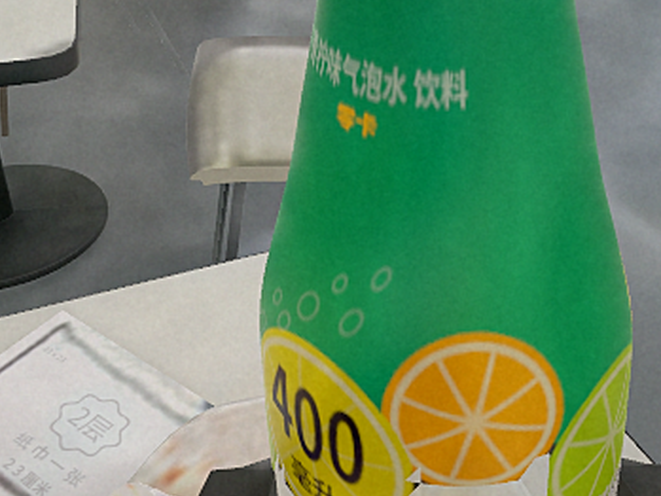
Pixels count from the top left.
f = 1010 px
[INFO] farther item, the chair at column 247, row 144 vs point column 190, row 381: The chair at column 247, row 144
[INFO] range to point column 220, row 281: 25.9 inches
[INFO] depth at point column 228, row 398: 22.5 inches
